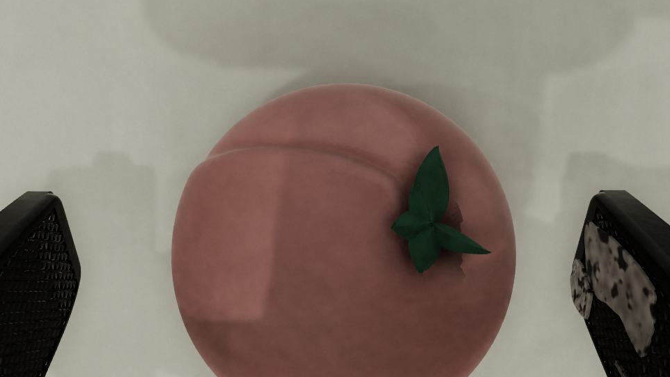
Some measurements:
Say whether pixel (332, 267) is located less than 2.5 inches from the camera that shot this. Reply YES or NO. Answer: NO.
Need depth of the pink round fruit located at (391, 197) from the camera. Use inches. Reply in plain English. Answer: The estimated depth of the pink round fruit located at (391, 197) from the camera is 3.9 inches.
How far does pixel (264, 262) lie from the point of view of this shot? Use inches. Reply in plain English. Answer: In this image, the depth of pixel (264, 262) is roughly 3.8 inches.
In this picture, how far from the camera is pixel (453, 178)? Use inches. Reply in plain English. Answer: The camera is separated from pixel (453, 178) by 4.1 inches.
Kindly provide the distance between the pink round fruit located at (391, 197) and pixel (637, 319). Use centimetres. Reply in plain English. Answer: The pink round fruit located at (391, 197) and pixel (637, 319) sit about 4.4 centimetres from each other.
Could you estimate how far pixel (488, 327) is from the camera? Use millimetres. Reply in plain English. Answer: Pixel (488, 327) lies at roughly 108 millimetres from the camera.
